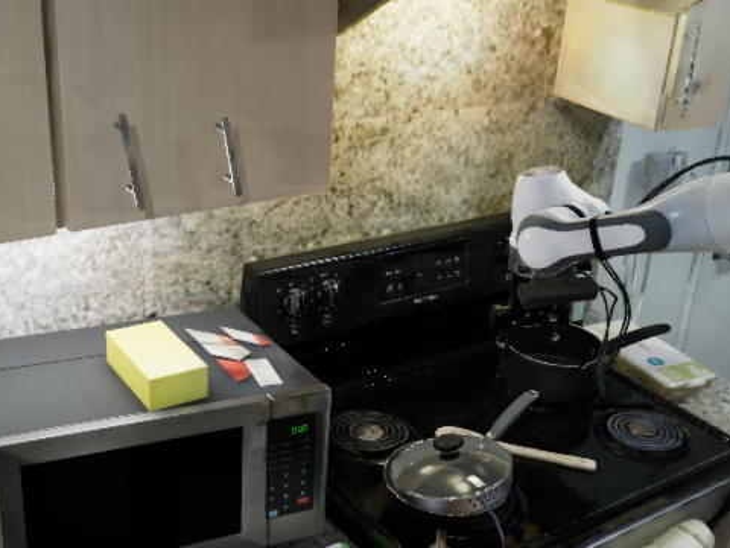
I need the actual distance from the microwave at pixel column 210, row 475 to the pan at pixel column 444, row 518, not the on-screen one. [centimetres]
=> Roughly 37 centimetres in a straight line.
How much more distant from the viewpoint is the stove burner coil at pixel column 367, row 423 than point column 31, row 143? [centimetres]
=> Estimated 65 centimetres.
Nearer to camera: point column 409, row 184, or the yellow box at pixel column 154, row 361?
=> That's the yellow box at pixel column 154, row 361.
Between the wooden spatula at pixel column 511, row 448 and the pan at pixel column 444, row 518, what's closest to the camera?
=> The pan is nearer.
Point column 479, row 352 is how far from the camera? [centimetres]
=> That's 216 centimetres.
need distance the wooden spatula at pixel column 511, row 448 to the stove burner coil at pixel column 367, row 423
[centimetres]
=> They're about 27 centimetres apart.
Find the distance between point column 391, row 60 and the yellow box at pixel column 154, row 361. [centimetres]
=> Close to 76 centimetres.
